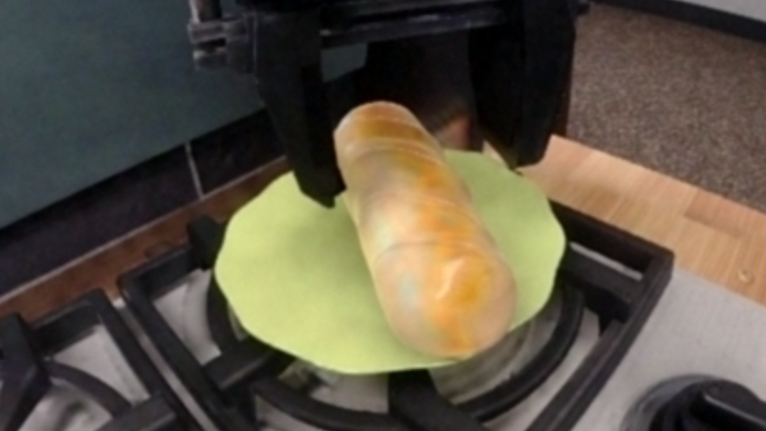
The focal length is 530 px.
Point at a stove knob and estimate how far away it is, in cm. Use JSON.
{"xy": [729, 420], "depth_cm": 8.4}
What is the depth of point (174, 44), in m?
0.17
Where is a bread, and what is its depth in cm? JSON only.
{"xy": [462, 305], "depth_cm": 10.0}
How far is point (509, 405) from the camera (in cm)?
11.0
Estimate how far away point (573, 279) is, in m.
0.14
